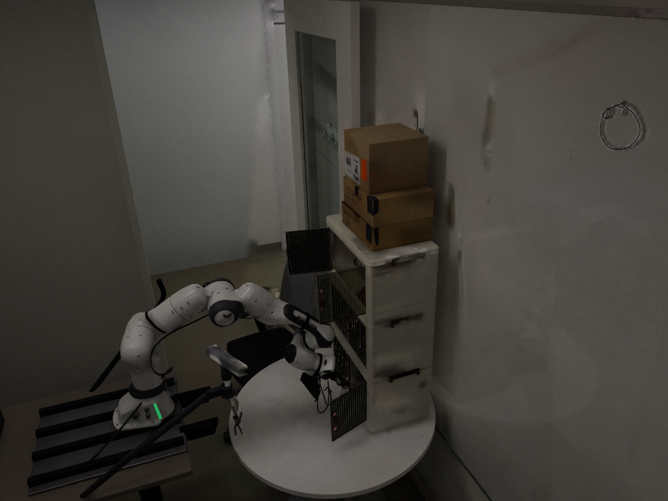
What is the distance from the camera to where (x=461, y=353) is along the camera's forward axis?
2187 millimetres

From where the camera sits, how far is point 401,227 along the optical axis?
2019 mm

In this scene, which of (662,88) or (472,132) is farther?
(472,132)

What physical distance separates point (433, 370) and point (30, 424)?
5.439ft

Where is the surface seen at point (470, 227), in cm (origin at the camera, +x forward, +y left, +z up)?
(195.7, -49.6, 8.4)

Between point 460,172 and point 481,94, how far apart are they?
30.1 cm

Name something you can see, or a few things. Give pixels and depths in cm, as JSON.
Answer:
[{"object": "brown cardboard box", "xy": [397, 147], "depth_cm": 194.1}]

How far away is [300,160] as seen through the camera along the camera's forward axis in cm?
327.8

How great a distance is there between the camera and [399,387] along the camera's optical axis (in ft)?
7.398

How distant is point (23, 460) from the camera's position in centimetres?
201.5

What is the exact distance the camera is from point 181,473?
1.939 m

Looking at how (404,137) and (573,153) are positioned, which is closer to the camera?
(573,153)

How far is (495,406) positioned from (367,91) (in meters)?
1.519

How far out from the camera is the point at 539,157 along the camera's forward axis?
1.553 m

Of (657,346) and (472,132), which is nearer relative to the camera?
(657,346)

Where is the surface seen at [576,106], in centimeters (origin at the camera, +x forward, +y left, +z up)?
(138.9, -62.8, 37.2)

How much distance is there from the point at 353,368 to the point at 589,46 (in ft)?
5.837

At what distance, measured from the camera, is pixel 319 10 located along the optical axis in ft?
8.414
